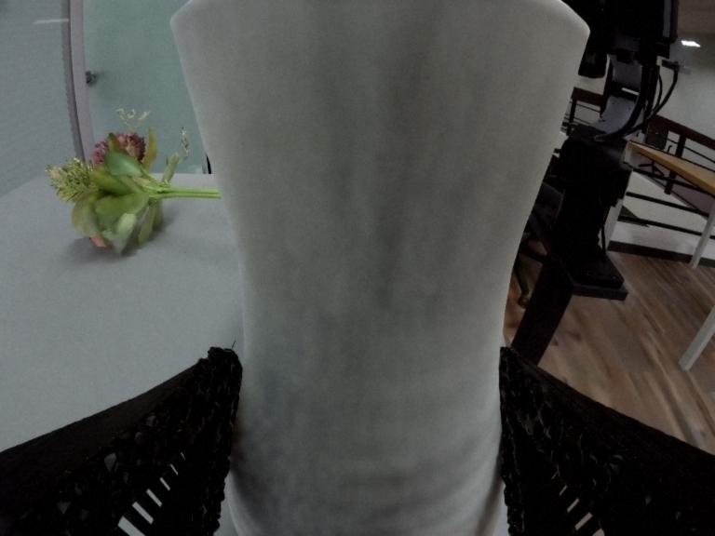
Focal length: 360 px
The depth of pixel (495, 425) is seven centimetres.
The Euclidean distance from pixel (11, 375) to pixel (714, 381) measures two hundred twenty-one centimetres.
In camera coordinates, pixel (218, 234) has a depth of forty-one centimetres.
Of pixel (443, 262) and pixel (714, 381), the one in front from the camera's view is pixel (443, 262).
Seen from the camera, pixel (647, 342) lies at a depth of one hundred twenty-eight centimetres.
